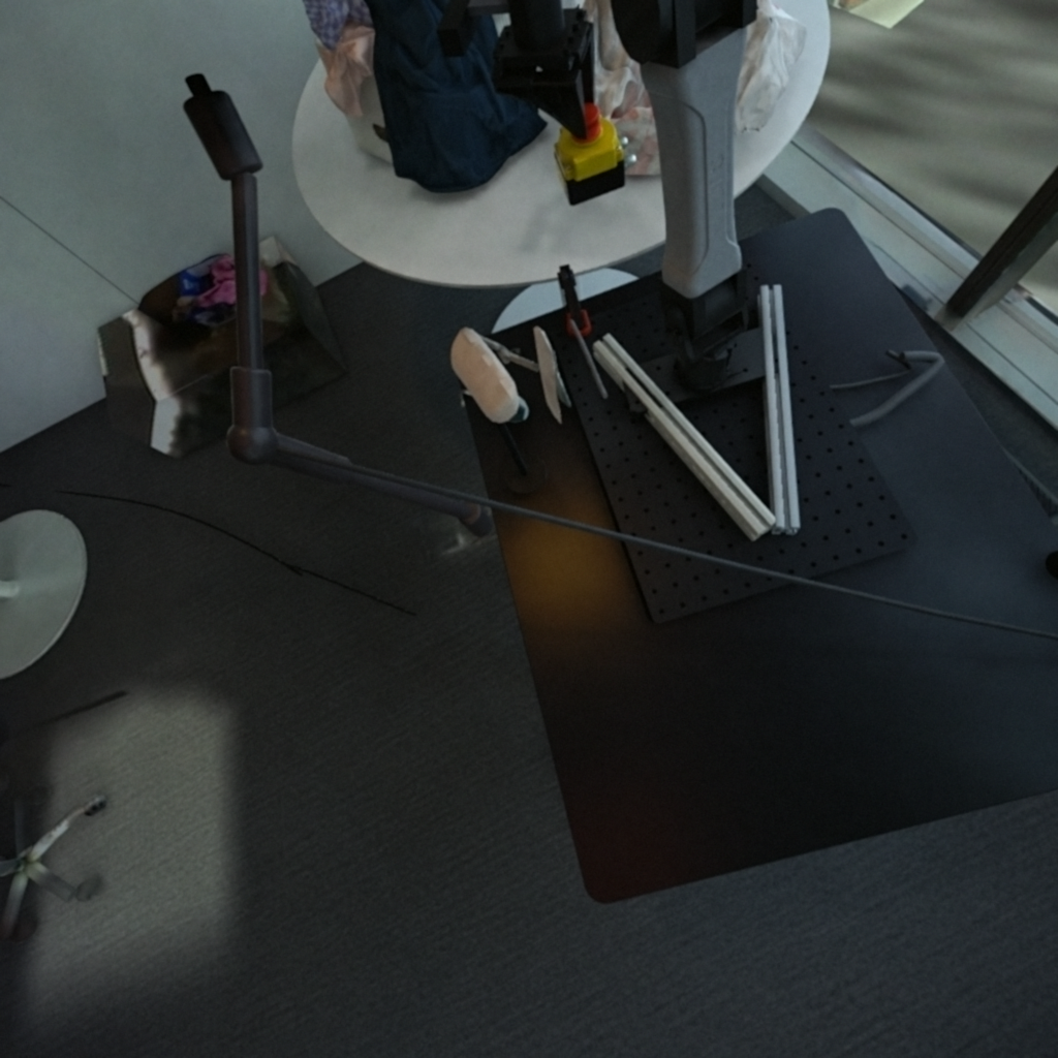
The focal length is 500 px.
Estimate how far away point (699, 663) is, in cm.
57.8
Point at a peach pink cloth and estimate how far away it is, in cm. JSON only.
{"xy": [346, 67], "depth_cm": 77.1}
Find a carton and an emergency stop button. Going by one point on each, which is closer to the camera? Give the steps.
Carton: pixel (136, 355), depth ~ 174.3 cm
Emergency stop button: pixel (607, 163), depth ~ 65.0 cm
Comparison: 65.0 < 174.3
Closer: emergency stop button
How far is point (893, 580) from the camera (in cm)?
56.7
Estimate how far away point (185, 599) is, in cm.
172.7
